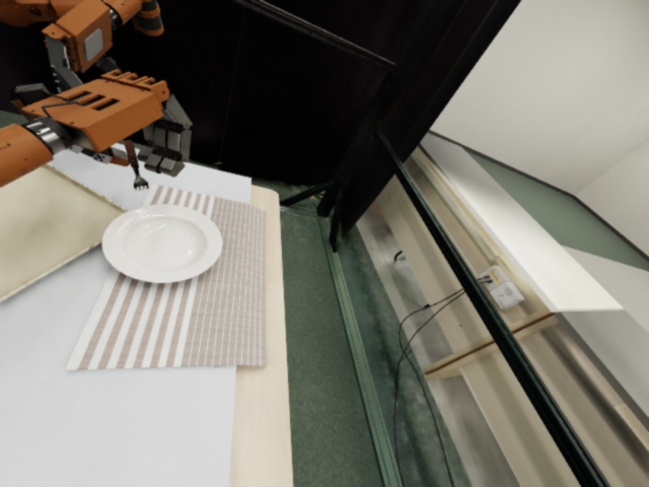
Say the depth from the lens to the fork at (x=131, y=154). I'd estimate 0.53 m.
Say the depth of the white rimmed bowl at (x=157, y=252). I'd estimate 0.55 m.
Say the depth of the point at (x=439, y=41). I'd estimate 1.28 m.
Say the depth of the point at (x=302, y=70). I'd estimate 1.49 m.
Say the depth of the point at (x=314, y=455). I'd estimate 0.99 m.
